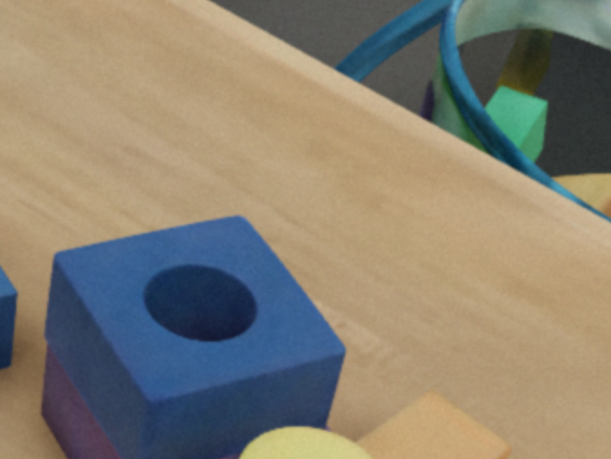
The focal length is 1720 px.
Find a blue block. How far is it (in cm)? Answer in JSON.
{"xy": [136, 346], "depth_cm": 55.6}
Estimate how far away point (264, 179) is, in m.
0.76
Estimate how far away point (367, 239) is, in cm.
74.3
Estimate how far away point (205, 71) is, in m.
0.81
